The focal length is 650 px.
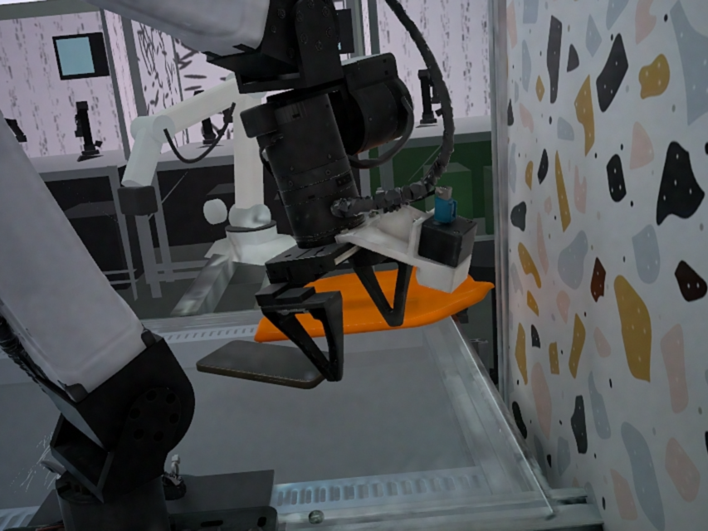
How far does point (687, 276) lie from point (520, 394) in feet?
1.13

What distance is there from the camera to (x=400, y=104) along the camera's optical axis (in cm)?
51.8

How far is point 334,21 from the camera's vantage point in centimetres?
45.4

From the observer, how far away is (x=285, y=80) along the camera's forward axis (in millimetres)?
450

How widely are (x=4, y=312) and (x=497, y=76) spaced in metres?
0.45

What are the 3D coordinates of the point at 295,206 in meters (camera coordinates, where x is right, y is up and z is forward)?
(-0.043, 0.044, 0.478)

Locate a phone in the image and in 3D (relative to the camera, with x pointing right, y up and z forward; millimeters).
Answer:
(266, 358), at (-99, -104, 729)

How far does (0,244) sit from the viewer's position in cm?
33.1

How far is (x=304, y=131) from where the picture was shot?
18.11 inches

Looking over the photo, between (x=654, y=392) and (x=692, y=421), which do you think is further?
(x=654, y=392)

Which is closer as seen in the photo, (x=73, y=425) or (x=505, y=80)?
(x=73, y=425)

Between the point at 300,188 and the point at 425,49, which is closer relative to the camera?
the point at 425,49

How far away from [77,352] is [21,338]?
36mm

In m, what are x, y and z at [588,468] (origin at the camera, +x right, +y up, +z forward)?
(0.166, -0.143, 0.462)

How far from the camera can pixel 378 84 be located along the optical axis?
1.681 ft

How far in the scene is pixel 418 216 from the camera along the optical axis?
455 millimetres

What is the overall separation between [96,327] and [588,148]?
322 mm

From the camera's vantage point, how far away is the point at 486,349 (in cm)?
94.9
